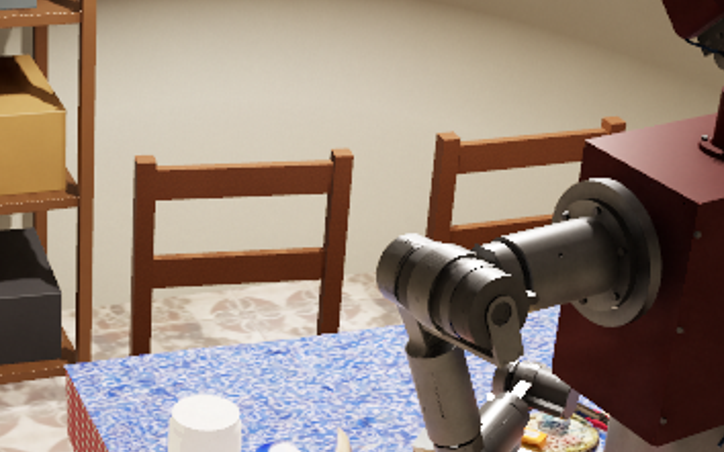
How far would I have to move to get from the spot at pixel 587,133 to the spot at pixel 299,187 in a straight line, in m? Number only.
0.62
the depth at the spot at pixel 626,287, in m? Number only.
1.80
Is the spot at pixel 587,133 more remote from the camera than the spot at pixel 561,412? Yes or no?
yes
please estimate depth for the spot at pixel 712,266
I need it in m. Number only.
1.81
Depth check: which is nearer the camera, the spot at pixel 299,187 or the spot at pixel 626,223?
spot at pixel 626,223
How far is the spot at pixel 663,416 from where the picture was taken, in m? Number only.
1.87
